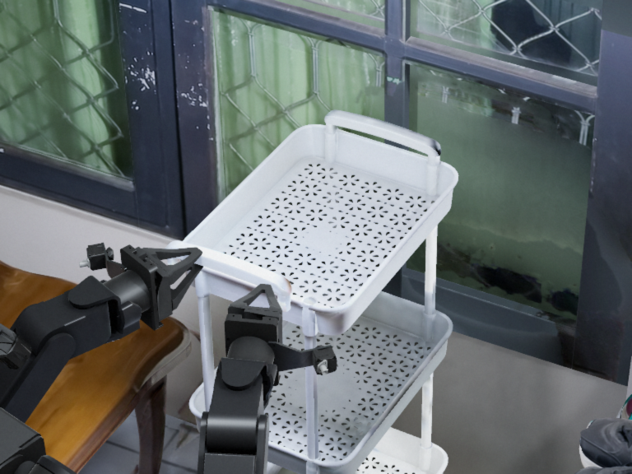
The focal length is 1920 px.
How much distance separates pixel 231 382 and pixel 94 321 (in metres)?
0.229

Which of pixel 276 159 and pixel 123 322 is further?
pixel 276 159

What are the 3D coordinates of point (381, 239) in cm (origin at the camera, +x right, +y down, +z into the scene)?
(9.3, 0.3, 274.3)

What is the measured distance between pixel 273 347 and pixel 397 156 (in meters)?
0.567

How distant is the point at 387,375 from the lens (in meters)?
2.935

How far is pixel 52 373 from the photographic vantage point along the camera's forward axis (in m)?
2.396

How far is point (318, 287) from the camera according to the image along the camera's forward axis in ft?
8.722

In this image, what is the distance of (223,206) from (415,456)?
0.668 metres

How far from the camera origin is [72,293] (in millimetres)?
2412

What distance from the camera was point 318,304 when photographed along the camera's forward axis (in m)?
2.629

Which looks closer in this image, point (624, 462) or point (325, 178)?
point (624, 462)

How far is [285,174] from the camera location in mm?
2868

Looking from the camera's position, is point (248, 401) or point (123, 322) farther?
point (123, 322)

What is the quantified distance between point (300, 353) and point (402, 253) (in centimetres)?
37.3

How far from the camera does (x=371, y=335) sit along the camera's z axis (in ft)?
9.875

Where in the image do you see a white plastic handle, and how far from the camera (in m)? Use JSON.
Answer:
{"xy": [262, 276], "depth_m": 2.475}

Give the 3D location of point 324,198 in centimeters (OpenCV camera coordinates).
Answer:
(1.3, -5.6, 282.1)

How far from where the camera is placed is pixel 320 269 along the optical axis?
269.0cm
